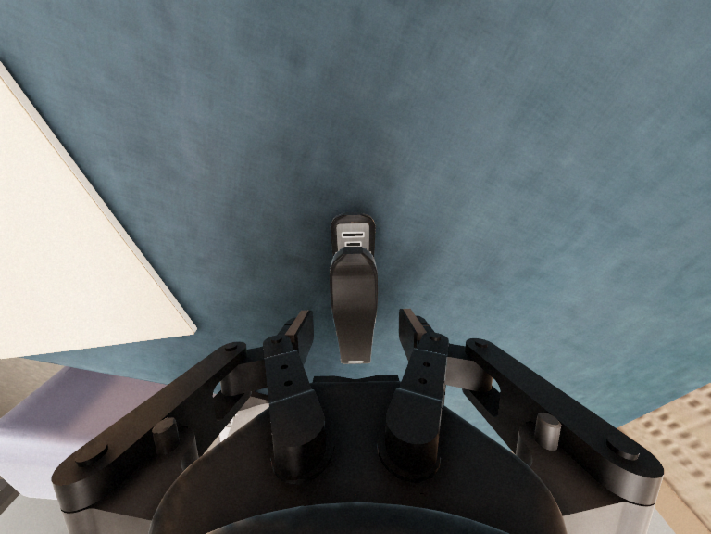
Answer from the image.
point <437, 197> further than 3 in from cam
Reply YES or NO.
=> YES
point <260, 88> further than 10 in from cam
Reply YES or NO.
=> NO
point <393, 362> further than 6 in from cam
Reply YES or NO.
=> YES
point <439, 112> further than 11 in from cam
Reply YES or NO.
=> NO
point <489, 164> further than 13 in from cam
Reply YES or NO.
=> NO
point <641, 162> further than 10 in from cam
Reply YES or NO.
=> NO
